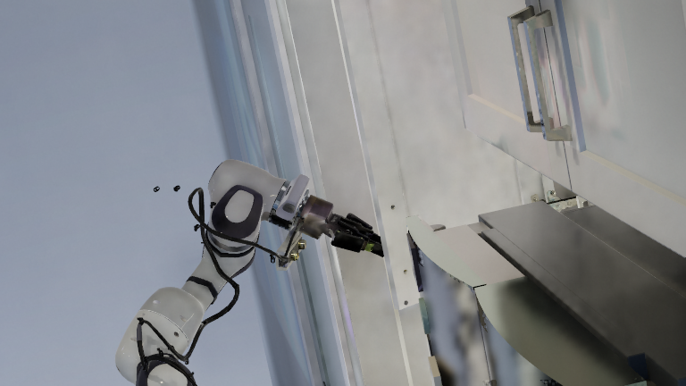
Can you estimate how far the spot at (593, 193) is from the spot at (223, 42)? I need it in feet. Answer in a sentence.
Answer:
It's about 10.5 feet.
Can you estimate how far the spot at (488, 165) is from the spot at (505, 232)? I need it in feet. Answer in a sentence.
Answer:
It's about 3.1 feet.
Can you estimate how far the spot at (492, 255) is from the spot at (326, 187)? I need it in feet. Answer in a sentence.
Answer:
It's about 3.9 feet.
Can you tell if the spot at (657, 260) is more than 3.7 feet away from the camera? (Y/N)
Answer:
Y
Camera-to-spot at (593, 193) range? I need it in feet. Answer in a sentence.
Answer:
It's about 6.1 feet away.
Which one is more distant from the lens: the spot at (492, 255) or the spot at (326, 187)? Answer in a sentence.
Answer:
The more distant is the spot at (326, 187).
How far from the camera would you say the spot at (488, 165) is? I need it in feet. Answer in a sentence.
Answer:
The depth is 10.7 feet.
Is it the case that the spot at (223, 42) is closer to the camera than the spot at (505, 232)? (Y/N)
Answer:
N
